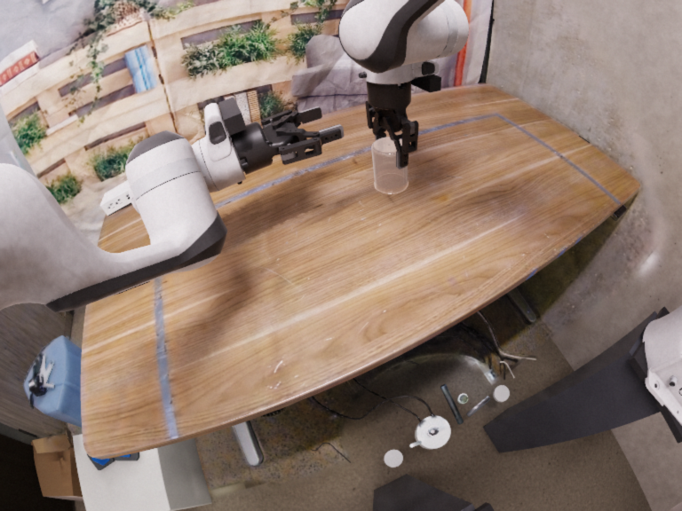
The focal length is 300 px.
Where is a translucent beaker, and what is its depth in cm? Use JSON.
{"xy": [382, 169], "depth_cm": 54.9}
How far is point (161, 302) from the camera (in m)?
0.489
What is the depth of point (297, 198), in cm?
62.4
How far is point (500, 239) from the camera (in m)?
0.499
